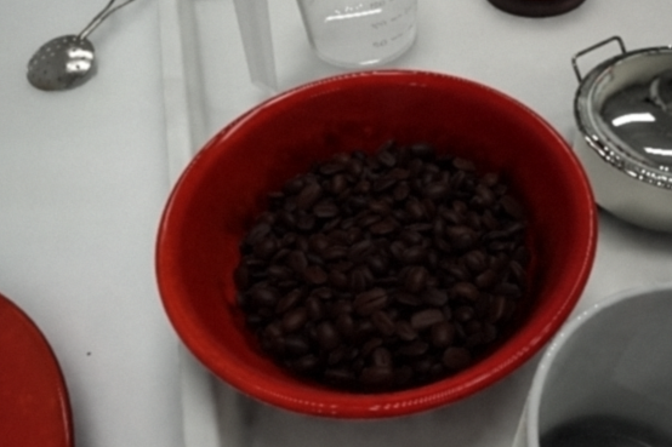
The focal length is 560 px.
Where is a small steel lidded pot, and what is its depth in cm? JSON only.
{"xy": [619, 194], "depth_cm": 25.3}
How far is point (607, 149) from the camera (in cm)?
24.2
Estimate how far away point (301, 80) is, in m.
0.34
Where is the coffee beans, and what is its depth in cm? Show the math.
Position in the image: (332, 282)
Edge pixels: (313, 296), (349, 263)
Size in the image = sqrt((349 - 313)**2 + (296 - 263)**2) = 49 px
Actual size ~ 2.0 cm
Distance = focal length * actual size / size in the image = 560 * 2.0 / 49 = 22.9 cm
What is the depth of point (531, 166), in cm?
23.3
